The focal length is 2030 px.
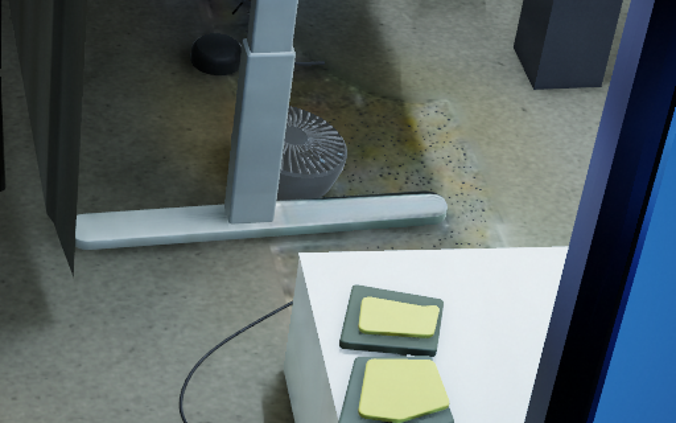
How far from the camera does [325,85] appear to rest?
387.1 centimetres

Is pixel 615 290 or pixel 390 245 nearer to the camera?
pixel 615 290

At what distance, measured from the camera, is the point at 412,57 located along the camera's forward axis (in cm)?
397.6

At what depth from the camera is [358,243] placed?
352.4 centimetres

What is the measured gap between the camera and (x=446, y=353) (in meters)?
2.978

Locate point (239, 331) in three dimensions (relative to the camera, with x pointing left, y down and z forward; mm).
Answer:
(160, 195, 3311)

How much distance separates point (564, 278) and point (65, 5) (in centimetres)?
123.4

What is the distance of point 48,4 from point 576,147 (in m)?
1.124

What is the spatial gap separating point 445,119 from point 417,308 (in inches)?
34.92

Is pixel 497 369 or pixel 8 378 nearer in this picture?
pixel 497 369

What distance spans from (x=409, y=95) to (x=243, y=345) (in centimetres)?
78.5

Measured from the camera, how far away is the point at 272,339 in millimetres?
3314

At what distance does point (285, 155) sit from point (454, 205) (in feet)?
1.044

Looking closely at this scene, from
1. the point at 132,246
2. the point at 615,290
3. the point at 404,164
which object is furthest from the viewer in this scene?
the point at 404,164

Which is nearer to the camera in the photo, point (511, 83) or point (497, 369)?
point (497, 369)

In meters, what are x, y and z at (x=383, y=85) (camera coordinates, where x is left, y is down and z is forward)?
(-0.087, -0.242, 3.894)

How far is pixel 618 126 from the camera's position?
1.895m

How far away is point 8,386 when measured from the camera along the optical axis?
124.42 inches

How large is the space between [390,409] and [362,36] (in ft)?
4.350

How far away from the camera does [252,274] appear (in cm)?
343.1

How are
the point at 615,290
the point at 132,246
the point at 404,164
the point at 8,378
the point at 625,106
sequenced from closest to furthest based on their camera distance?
the point at 625,106 → the point at 615,290 → the point at 8,378 → the point at 132,246 → the point at 404,164

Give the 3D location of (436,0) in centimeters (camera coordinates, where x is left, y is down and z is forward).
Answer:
(-20.0, -42.9, 414.1)

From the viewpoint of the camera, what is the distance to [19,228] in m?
3.450
